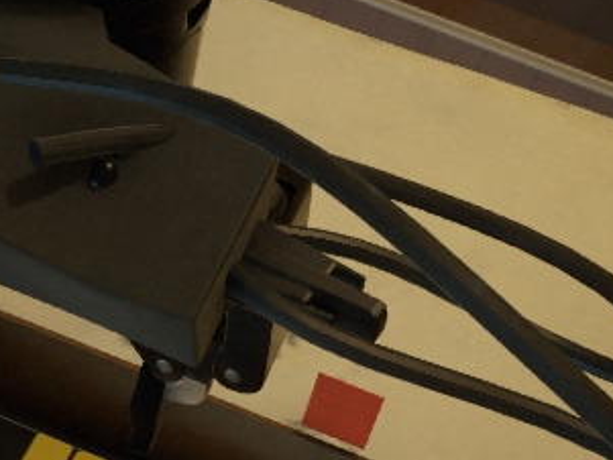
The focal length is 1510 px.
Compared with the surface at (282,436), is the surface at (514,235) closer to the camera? Yes.
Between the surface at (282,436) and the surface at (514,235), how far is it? Around 324 millimeters.
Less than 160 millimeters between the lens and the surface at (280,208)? No.
